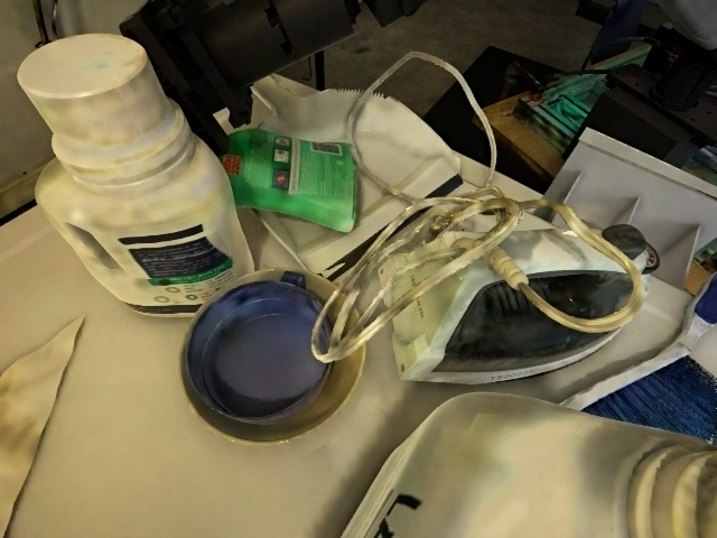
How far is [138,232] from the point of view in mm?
239

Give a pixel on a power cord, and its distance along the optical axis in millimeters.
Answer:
(490, 188), 292 millimeters

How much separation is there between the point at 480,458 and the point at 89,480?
0.297 m

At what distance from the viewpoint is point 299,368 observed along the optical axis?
1.014 feet

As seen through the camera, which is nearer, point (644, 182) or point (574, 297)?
point (574, 297)

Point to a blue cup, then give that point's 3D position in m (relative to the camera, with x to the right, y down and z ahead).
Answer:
[226, 351], at (-0.113, 0.070, 0.314)

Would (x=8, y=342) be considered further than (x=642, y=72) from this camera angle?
No

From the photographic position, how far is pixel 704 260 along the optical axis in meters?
0.628

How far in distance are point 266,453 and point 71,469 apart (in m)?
0.147

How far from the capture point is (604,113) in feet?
1.993

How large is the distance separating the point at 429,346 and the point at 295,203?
19.3 cm

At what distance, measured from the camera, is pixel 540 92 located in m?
0.808

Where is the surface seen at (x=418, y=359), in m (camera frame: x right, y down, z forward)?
(0.044, 0.066, 0.270)

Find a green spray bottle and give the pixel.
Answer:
[305, 179]

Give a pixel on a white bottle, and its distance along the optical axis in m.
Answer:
(154, 276), 0.284 m

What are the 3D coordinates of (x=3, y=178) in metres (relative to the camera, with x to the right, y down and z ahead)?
(-0.457, -0.116, 0.474)

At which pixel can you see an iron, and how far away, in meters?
(444, 306), 0.253 meters

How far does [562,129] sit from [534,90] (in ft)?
0.370

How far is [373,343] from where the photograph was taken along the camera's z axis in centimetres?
34.6

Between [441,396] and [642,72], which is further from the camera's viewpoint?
[642,72]

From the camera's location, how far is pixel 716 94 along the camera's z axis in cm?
70.0

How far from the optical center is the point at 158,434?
297 mm
